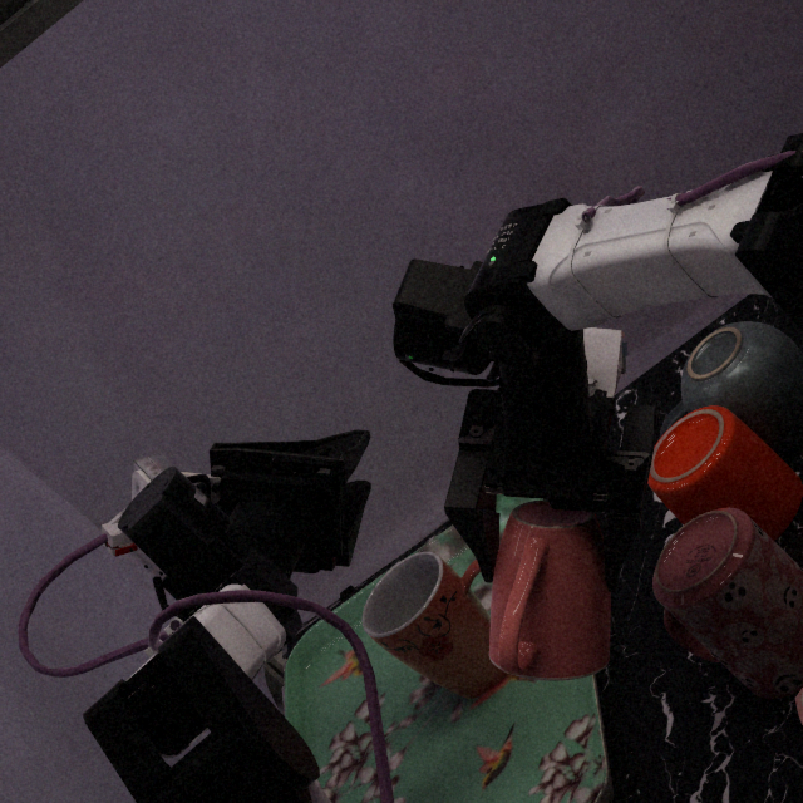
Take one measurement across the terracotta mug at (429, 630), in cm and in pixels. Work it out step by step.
Real size ≈ 10.6 cm
Edge pixels: (410, 555), (444, 687)
Size in pixels = √((444 − 410)² + (687 − 555)²) = 136 px
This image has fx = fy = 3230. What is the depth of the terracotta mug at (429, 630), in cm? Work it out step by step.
Distance from the camera = focal length × real size ÷ size in pixels = 3230 × 10.6 ÷ 136 = 251.8 cm
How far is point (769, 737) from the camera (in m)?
2.254
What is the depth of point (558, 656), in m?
2.149
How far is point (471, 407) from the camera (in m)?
2.188
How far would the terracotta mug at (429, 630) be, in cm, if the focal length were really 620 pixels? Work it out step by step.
Distance from the camera = focal length × real size ÷ size in pixels = 620 × 10.6 ÷ 136 = 48.3 cm
